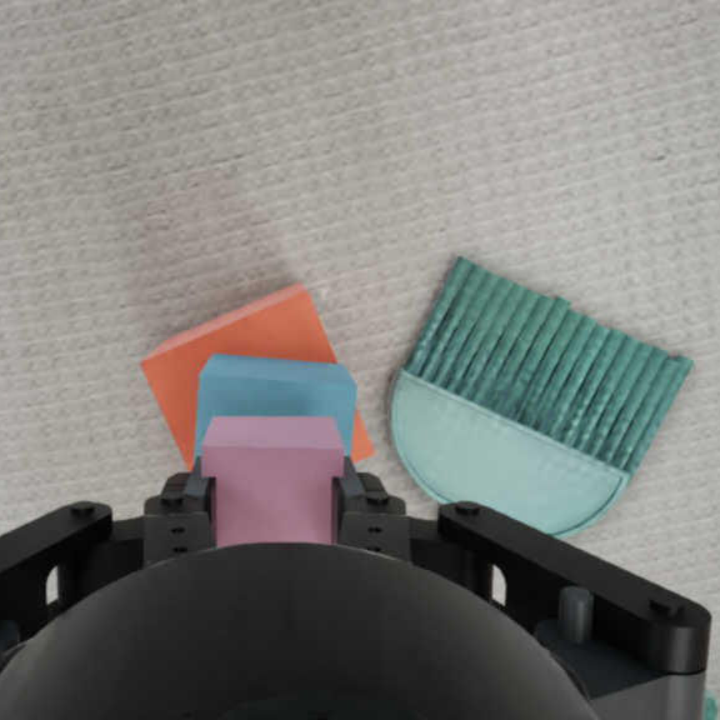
**Check the distance from my fingertips to the green hand brush near 488,431.
A) 7.3 inches
B) 4.4 inches**
A

**From the wrist camera view, how far is the orange cube near 304,339 from the fingertips?
A) 1.5 inches
B) 3.9 inches
C) 2.4 inches
D) 6.1 inches**
B

